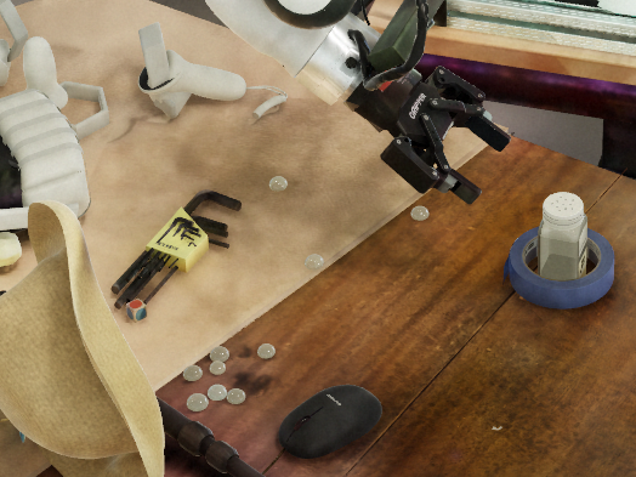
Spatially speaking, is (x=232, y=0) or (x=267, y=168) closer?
(x=232, y=0)

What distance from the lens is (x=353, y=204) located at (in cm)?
282.0

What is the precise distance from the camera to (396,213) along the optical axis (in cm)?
280.5

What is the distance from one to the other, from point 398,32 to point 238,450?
0.434 meters

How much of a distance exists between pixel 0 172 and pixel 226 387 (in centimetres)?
35.3

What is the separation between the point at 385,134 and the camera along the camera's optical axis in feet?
9.561

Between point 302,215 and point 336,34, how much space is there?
0.944 feet

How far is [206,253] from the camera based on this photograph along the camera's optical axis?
9.080ft

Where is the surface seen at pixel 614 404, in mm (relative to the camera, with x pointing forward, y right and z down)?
(2563, 291, 163)

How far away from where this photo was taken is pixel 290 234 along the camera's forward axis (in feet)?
9.137

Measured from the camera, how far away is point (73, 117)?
2.964 m

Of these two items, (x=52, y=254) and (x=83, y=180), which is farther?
(x=83, y=180)

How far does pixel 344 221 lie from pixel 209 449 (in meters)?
0.401

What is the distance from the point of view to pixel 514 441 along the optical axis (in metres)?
2.530

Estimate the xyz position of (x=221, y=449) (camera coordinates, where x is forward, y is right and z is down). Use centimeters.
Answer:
(248.4, -9.1, 20.0)

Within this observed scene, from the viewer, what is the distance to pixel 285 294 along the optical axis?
2.710 m
